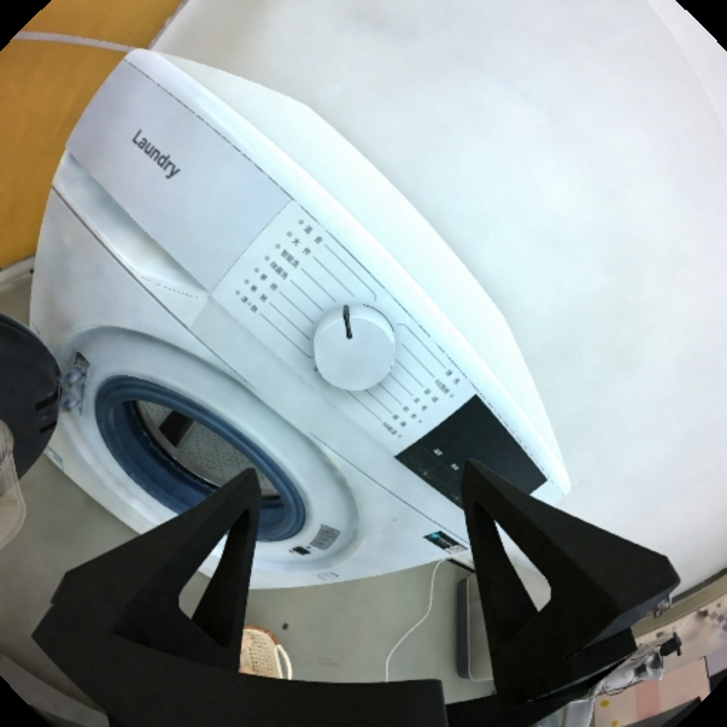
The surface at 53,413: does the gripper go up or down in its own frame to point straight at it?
down
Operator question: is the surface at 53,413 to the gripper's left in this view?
yes
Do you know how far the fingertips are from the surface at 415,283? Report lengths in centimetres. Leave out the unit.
16
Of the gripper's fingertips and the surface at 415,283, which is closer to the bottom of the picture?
the gripper's fingertips
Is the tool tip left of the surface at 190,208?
no
